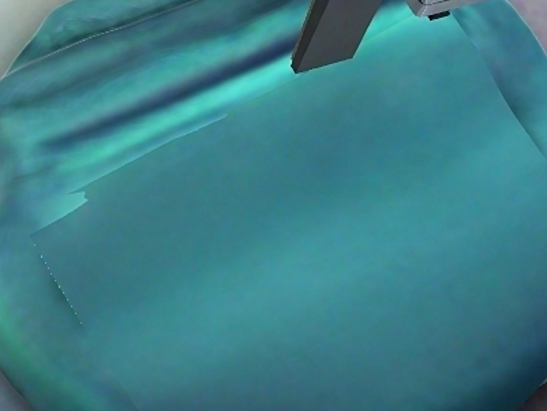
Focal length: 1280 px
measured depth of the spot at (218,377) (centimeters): 50.9
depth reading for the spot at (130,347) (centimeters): 51.1
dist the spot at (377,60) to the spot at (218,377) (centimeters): 15.4
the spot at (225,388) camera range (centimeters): 50.8
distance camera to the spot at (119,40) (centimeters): 57.7
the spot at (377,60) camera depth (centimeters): 55.7
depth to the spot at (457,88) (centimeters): 55.5
